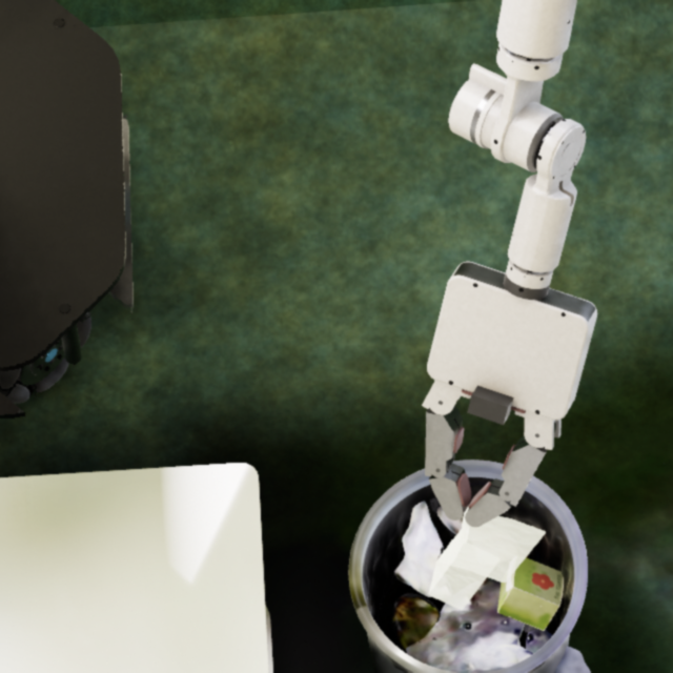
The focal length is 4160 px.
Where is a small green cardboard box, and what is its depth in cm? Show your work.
Position in the image: (530, 595)
Opposite edges: (519, 621), (542, 564)
Size in pixels = √((542 - 519)² + (621 - 564)²) = 61 px
Physical size ≈ 7.0 cm
Distance from the camera = focal length · physical size / size in pixels = 4160 · 7.0 / 61 = 477.4 cm
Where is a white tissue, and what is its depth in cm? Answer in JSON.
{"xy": [424, 564], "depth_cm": 461.9}
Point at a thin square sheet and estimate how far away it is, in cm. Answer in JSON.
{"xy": [500, 555], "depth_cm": 453.5}
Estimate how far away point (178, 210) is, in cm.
507.1
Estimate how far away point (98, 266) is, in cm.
474.6
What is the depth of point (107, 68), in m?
4.865
